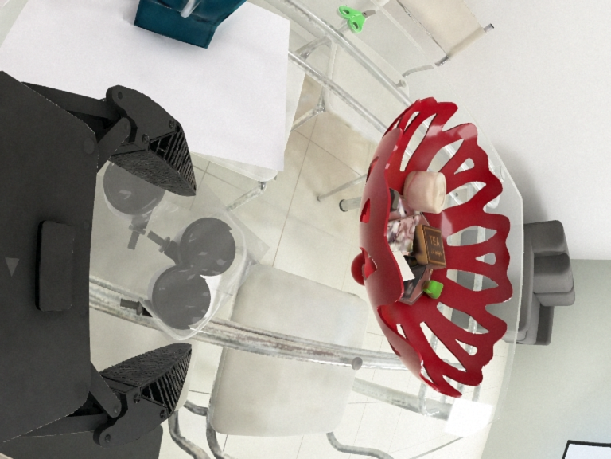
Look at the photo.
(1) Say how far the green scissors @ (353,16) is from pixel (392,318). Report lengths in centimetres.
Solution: 44.4 cm
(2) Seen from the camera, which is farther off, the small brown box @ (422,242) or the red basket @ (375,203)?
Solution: the small brown box
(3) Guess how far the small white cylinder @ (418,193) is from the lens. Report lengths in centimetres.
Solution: 34.0 cm
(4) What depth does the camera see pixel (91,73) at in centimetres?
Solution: 17.9 cm
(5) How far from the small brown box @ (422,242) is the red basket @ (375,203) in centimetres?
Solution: 16.3 cm
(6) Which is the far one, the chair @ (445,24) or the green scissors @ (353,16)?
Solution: the chair
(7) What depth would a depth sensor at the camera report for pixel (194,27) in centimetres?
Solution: 21.8 cm
